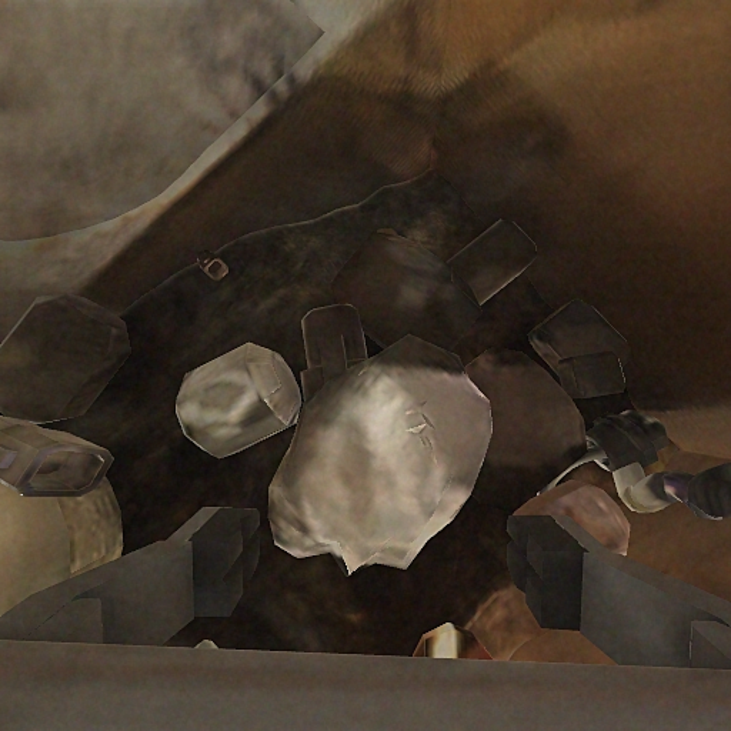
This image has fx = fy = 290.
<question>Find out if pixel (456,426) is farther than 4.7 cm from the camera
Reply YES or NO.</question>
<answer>YES</answer>
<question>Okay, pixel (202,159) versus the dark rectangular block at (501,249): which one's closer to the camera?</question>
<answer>The nearer to the camera, of pixel (202,159) and the dark rectangular block at (501,249), is pixel (202,159).</answer>
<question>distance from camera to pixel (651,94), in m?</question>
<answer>Seen from the camera, pixel (651,94) lies at a depth of 0.091 m.</answer>
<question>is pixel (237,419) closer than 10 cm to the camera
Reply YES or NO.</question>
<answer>YES</answer>
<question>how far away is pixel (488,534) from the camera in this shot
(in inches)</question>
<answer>Pixel (488,534) appears at a camera distance of 6.0 in.</answer>
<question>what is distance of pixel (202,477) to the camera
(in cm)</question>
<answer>In camera coordinates, pixel (202,477) has a depth of 13.4 cm.</answer>
